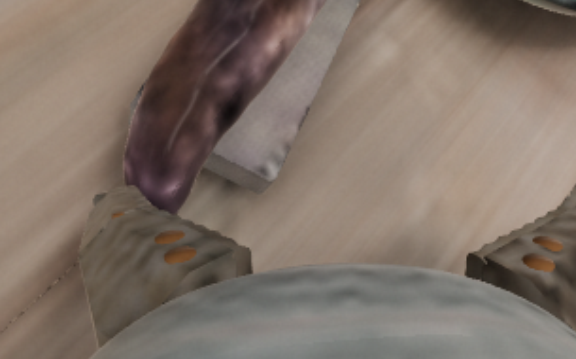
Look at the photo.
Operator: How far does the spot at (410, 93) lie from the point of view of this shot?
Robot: It's 29.9 cm away.
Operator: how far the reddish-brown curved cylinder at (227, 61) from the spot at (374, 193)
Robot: It's about 10.1 cm.
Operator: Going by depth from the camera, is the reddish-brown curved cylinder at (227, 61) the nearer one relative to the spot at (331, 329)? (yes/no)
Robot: No.
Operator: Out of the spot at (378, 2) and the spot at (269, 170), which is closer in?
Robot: The spot at (269, 170) is the nearer one.
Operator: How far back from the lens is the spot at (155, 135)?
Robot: Roughly 21.2 cm.
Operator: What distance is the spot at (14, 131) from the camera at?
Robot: It's roughly 24.9 cm from the lens.
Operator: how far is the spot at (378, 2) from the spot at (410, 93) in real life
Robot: roughly 5.2 cm
